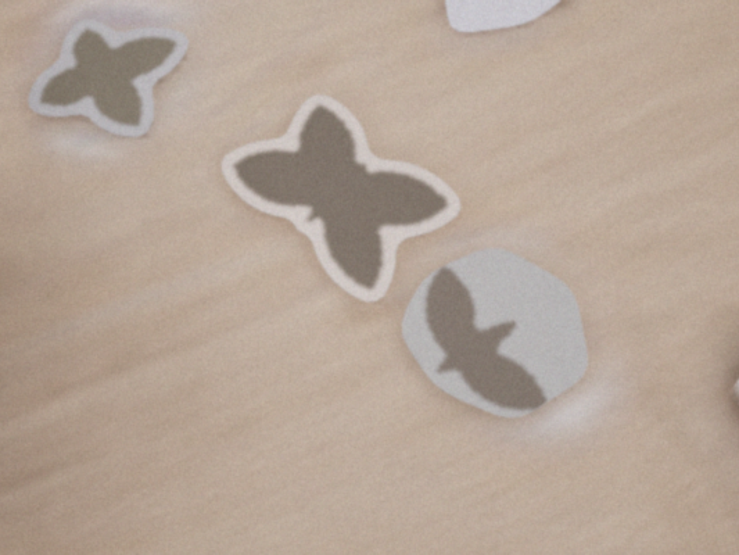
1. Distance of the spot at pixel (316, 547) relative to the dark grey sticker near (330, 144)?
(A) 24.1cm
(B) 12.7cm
(B) 12.7cm
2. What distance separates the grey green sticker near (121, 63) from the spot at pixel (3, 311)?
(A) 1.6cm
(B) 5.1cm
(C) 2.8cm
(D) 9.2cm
(D) 9.2cm
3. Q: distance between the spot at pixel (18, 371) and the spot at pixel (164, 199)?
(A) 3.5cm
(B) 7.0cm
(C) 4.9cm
(B) 7.0cm
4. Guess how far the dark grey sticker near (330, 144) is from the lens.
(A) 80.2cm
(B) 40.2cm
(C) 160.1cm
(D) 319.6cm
(B) 40.2cm
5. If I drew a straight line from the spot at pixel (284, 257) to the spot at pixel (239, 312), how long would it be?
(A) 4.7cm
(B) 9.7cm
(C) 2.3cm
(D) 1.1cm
(C) 2.3cm
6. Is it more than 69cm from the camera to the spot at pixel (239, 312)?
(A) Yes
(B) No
(B) No
